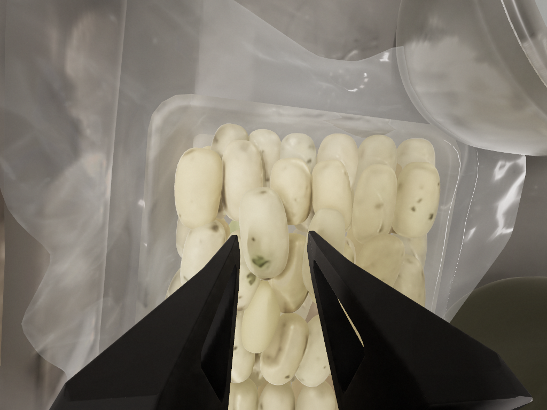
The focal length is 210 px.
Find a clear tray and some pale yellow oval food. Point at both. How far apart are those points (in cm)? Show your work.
Clear tray: at (355, 123), depth ≈ 17.0 cm
Pale yellow oval food: at (421, 213), depth ≈ 15.2 cm
Gap across the image ≈ 8.3 cm
Depth gap = 17.0 − 15.2 = 1.8 cm
Straight-line distance = √(gap across the image² + depth gap²) = √(8.3² + 1.8²) = 8.5 cm
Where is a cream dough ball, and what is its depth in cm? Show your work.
Position in the image: (256, 209)
Edges: (259, 187), (268, 278)
Apparent size = √((268 − 259)² + (278 − 187)²) = 91 px
Physical size ≈ 5.6 cm
Distance from the camera = focal length × physical size ÷ apparent size = 210 × 5.6 ÷ 91 = 12.9 cm
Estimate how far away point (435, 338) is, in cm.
4.3
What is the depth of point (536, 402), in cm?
11.1
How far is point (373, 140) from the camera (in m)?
0.17
